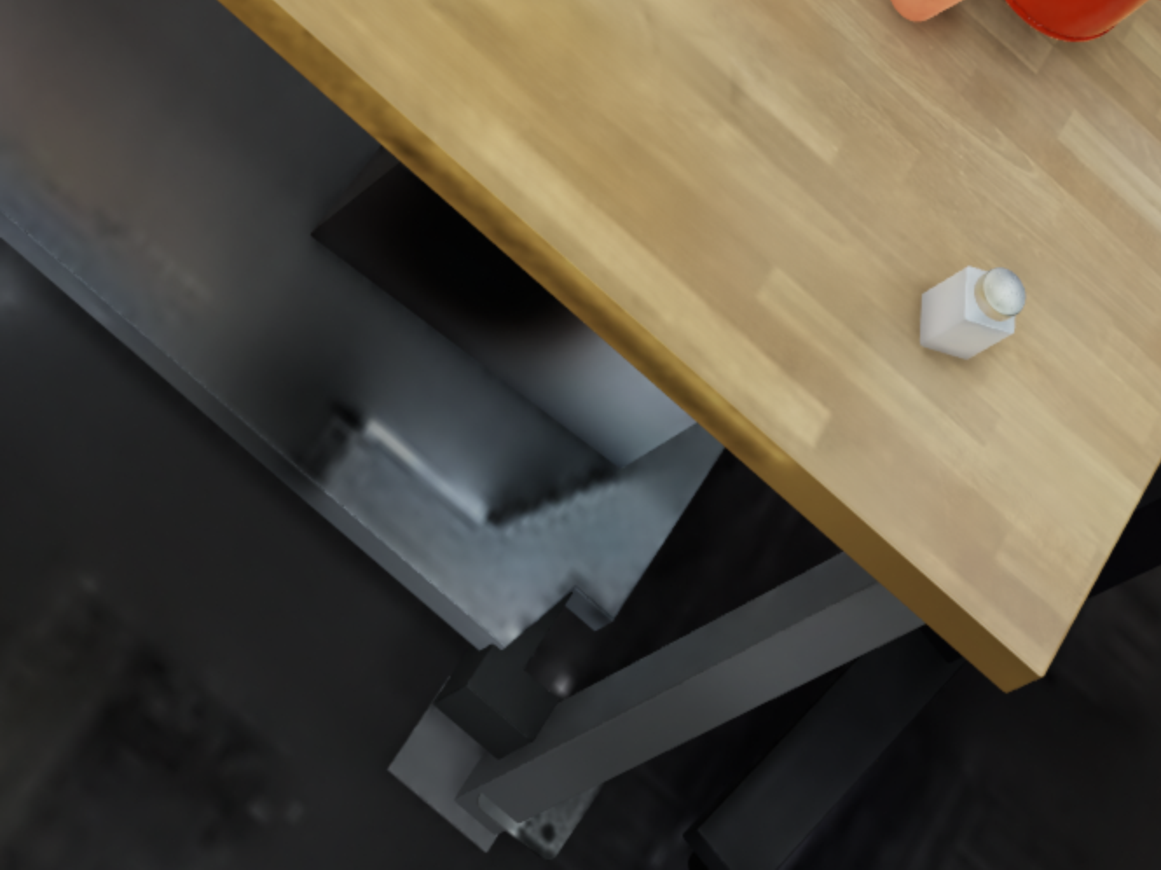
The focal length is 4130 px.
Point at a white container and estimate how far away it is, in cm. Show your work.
Position in the image: (954, 311)
Edge pixels: (950, 278), (989, 346)
Span in pixels = sqrt((989 - 950)**2 + (346 - 278)**2) = 78 px
Physical span ~ 4.7 cm
Distance = focal length * physical span / span in pixels = 4130 * 4.7 / 78 = 248.9 cm
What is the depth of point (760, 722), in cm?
316.2
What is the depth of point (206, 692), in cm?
292.1
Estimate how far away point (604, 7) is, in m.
2.415
